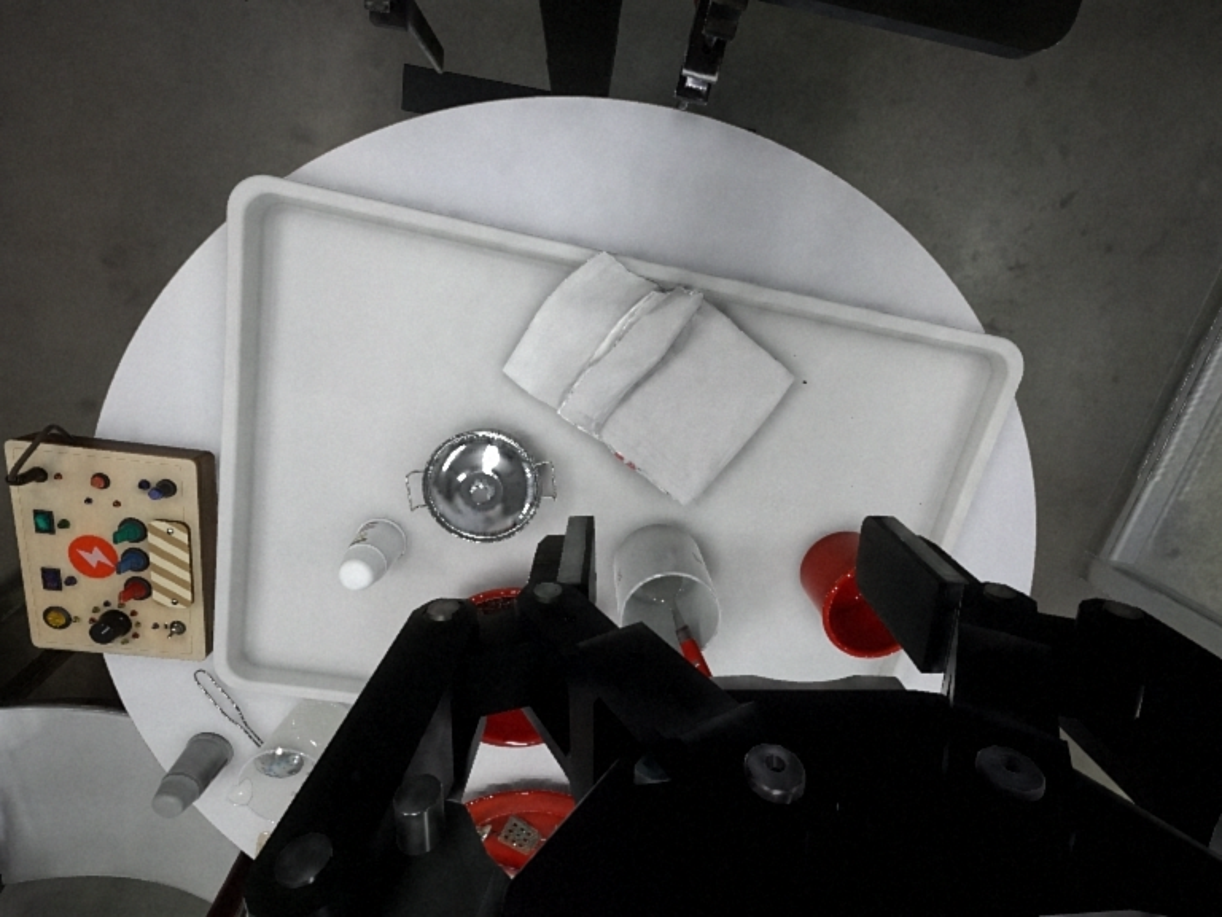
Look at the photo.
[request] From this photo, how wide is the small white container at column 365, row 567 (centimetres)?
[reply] 4.1 cm
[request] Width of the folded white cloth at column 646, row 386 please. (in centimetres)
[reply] 14.4 cm
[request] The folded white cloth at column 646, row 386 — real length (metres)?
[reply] 0.204 m
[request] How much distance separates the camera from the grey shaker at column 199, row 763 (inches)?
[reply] 23.2 in
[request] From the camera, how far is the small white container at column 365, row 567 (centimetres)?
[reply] 49.4 cm
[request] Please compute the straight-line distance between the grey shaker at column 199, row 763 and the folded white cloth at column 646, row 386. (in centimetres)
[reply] 55.4 cm
